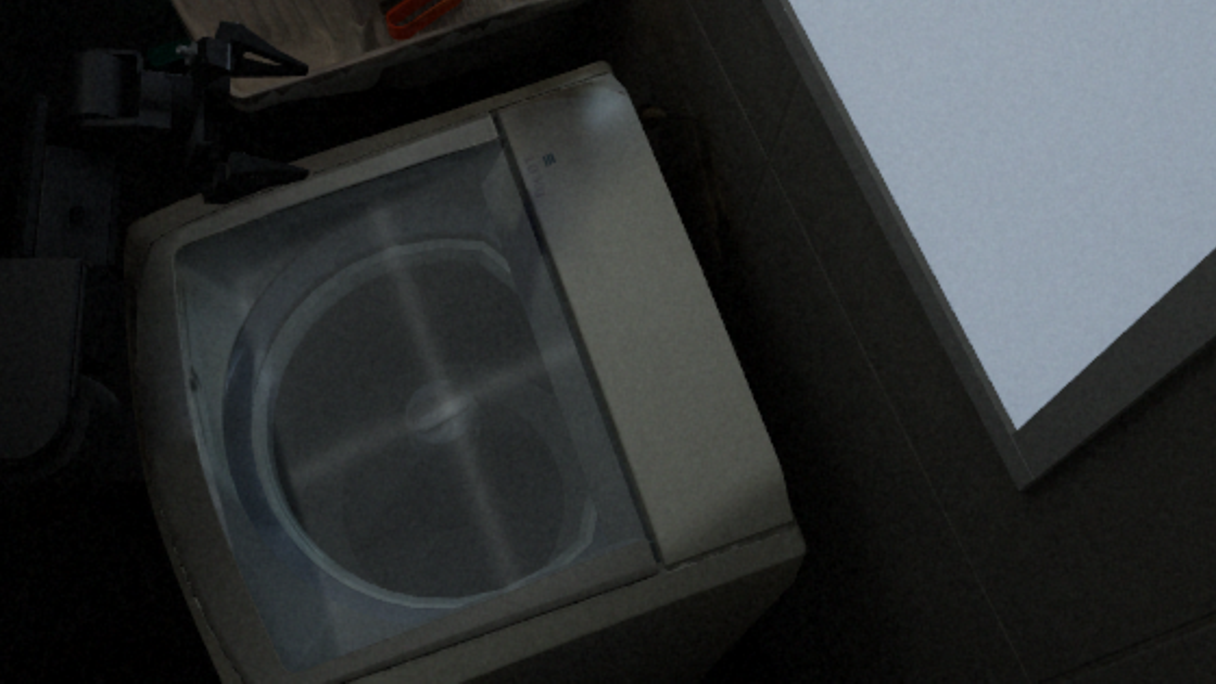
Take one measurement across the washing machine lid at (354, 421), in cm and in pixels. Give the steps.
Actual size ≈ 43.1 cm
Edge pixels: (158, 494), (572, 341)
Size in the image = √((572 - 158)² + (494 - 341)²) = 441 px
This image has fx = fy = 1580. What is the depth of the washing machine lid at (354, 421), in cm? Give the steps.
Depth = focal length × actual size / size in the image = 1580 × 43.1 / 441 = 154.4 cm
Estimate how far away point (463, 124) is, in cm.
163.1
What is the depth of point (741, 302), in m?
1.816
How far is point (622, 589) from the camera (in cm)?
145.2
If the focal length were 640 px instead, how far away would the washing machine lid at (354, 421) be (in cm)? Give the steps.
Depth = focal length × actual size / size in the image = 640 × 43.1 / 441 = 62.5 cm
